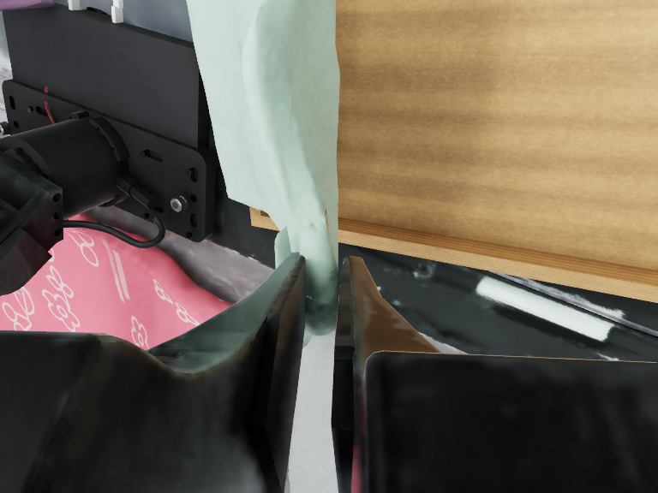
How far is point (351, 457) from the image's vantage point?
89 millimetres

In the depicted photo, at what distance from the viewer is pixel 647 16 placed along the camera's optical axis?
216 mm

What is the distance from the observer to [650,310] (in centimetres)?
27.0

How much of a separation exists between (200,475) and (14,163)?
336 millimetres

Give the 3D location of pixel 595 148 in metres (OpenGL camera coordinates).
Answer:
(0.121, 0.044, -0.245)

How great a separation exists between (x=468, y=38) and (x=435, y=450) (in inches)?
9.95

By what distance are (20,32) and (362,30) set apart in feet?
0.88

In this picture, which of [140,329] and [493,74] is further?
[140,329]

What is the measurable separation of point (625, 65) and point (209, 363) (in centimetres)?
22.9

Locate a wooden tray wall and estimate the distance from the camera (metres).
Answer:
(475,250), 0.280 metres

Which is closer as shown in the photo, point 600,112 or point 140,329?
point 600,112

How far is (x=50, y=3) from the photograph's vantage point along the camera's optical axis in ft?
1.18

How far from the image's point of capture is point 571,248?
0.27m

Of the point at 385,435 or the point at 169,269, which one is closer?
the point at 385,435

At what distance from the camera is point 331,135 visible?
0.602ft

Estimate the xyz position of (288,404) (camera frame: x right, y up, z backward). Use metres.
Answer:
(-0.009, -0.035, -0.120)

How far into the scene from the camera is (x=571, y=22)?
23.0 cm

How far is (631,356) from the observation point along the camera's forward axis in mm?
287
